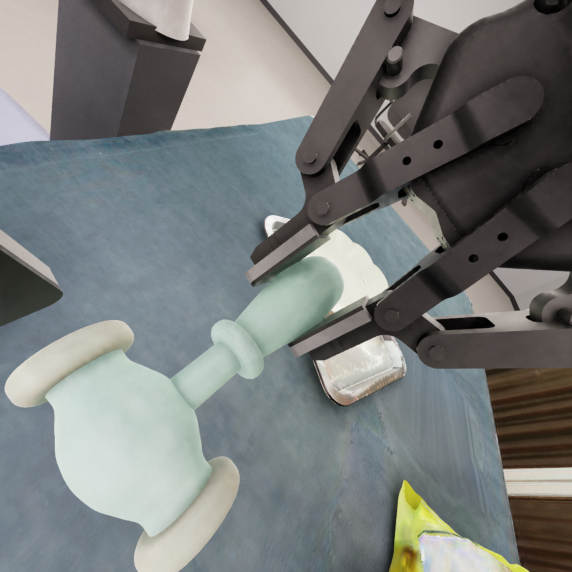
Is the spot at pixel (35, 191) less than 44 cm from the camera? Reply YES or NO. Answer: YES
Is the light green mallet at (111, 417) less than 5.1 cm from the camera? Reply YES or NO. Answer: NO
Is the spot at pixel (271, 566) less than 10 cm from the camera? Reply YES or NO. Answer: NO
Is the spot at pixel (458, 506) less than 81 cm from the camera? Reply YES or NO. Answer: YES
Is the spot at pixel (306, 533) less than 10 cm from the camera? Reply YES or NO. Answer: NO
